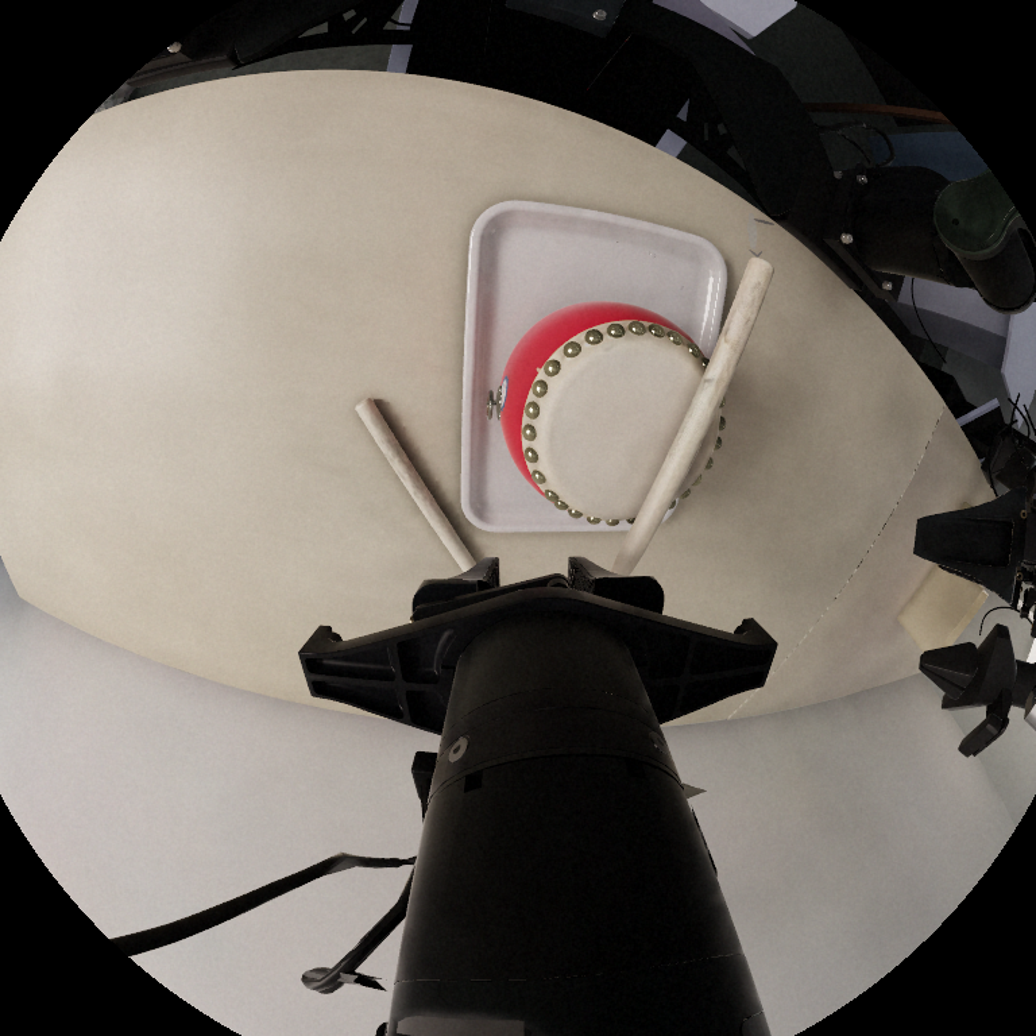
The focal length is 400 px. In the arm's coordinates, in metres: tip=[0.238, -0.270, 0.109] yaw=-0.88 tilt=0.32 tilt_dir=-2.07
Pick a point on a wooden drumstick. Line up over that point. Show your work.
Wooden drumstick: at (417, 484)
Going straight down, the gripper lands at: (506, 463)
Offset right in the image ≈ -0.072 m
Offset up in the image ≈ -0.008 m
Image right, in the arm's axes = (cos(yaw), sin(yaw)) = (cos(-0.88), sin(-0.88)) = (0.637, -0.771)
Image up, in the arm's axes = (-sin(yaw), cos(yaw)) = (0.771, 0.637)
Move = offset right · image right + offset up · image up = -0.072 · (0.637, -0.771) + (-0.008) · (0.771, 0.637) = (-0.052, 0.050) m
New position = tip + move = (0.238, -0.270) + (-0.052, 0.050) = (0.186, -0.220) m
Length of the move = √((-0.052)² + 0.050²) = 0.072 m
Lined up to begin with (within 0.02 m)? 0.072 ≥ 0.02, so no
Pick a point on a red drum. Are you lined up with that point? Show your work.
Red drum: at (592, 359)
Going straight down, the gripper lands at: (506, 463)
Offset right in the image ≈ 0.033 m
Offset up in the image ≈ 0.104 m
Image right, in the arm's axes = (cos(yaw), sin(yaw)) = (cos(-0.88), sin(-0.88)) = (0.637, -0.771)
Image up, in the arm's axes = (-sin(yaw), cos(yaw)) = (0.771, 0.637)
Move = offset right · image right + offset up · image up = 0.033 · (0.637, -0.771) + 0.104 · (0.771, 0.637) = (0.101, 0.041) m
New position = tip + move = (0.238, -0.270) + (0.101, 0.041) = (0.339, -0.229) m
Length of the move = √(0.101² + 0.041²) = 0.109 m
Lined up (within 0.02 m)? 0.109 ≥ 0.02, so no
